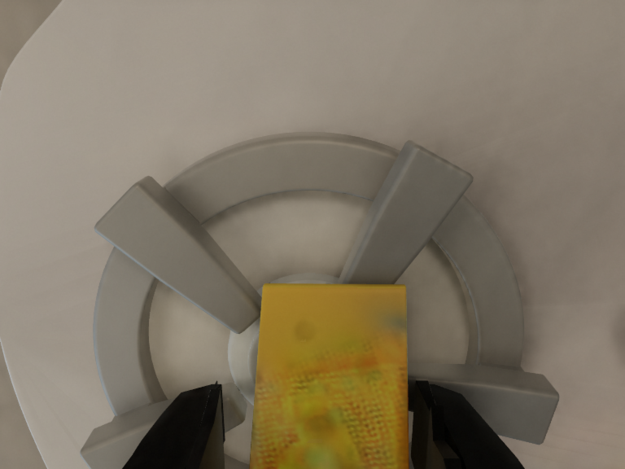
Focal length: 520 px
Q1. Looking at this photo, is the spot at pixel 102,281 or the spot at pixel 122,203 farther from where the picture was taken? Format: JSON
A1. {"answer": "spot at pixel 102,281"}

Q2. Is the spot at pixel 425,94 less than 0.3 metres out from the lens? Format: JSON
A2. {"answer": true}

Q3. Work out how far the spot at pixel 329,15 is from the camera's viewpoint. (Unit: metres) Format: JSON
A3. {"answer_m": 0.138}

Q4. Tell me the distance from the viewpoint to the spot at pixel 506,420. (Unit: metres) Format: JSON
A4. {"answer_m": 0.148}

